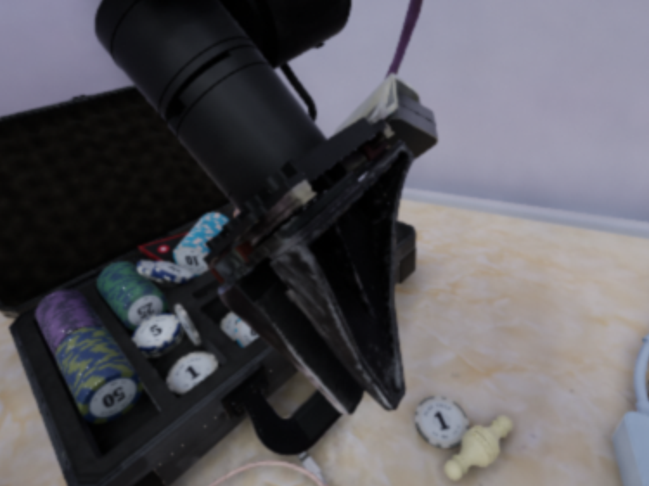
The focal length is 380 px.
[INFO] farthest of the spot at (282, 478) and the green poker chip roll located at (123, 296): the green poker chip roll located at (123, 296)
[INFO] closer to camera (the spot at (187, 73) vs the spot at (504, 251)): the spot at (187, 73)
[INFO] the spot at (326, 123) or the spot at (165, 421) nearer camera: the spot at (165, 421)
